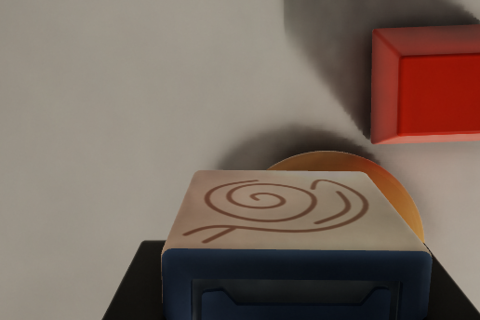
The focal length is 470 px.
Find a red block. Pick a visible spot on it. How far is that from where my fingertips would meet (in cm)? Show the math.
Where the fingertips would meet: pixel (280, 300), depth ≈ 7.4 cm
Red block: pixel (447, 70), depth ≈ 13.5 cm
Forward = object depth - fingertip depth = 13.5 - 7.4 = 6.1 cm
Right of the fingertips ≈ 5.2 cm
Down from the fingertips ≈ -4.4 cm
Distance = √(forward² + right² + down²) = √(6.1² + 5.2² + (-4.4)²) = 9.1 cm
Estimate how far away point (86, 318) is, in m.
0.185
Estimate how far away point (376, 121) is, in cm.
16.2
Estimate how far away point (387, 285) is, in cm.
5.1
